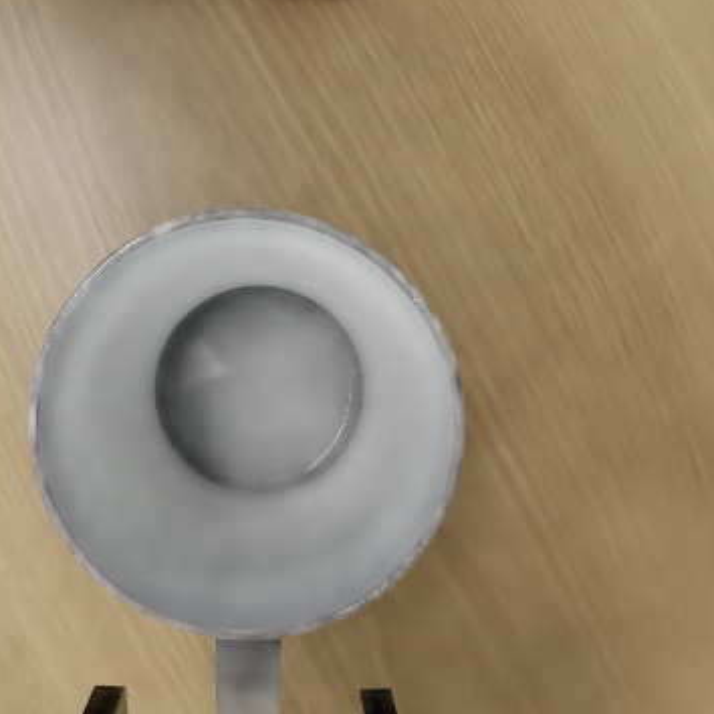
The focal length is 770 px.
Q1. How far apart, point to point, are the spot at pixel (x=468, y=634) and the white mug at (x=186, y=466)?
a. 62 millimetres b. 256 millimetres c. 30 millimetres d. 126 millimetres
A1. d.

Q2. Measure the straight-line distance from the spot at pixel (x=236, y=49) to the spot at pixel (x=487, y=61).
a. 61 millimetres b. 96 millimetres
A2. b.

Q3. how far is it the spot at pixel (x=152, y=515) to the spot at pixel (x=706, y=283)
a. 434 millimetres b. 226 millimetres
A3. b.

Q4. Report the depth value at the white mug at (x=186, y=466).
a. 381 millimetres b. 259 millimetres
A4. b.

